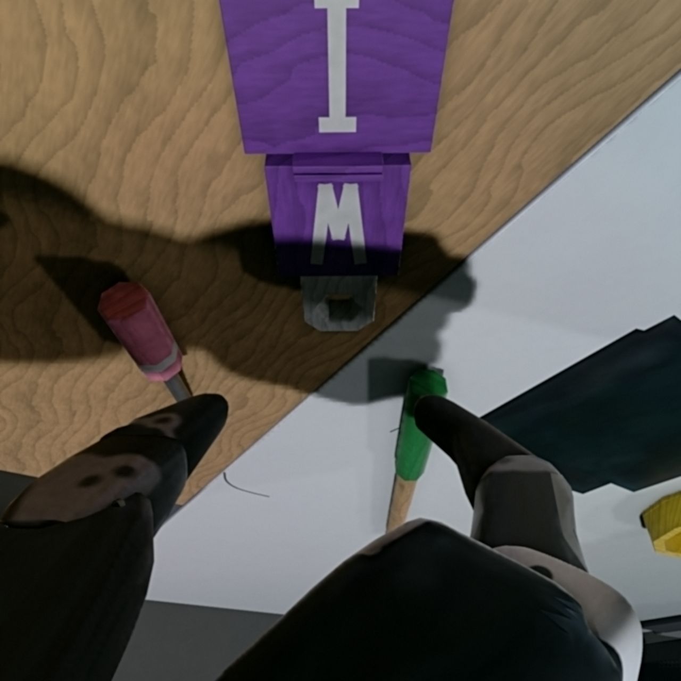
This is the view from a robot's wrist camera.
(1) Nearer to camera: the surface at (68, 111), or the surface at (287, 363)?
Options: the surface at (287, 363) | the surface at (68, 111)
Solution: the surface at (68, 111)
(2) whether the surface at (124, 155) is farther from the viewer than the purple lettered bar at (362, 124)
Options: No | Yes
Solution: Yes
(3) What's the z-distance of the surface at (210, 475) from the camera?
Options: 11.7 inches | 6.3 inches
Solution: 11.7 inches
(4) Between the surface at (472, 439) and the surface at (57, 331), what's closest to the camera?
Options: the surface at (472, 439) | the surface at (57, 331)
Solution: the surface at (472, 439)
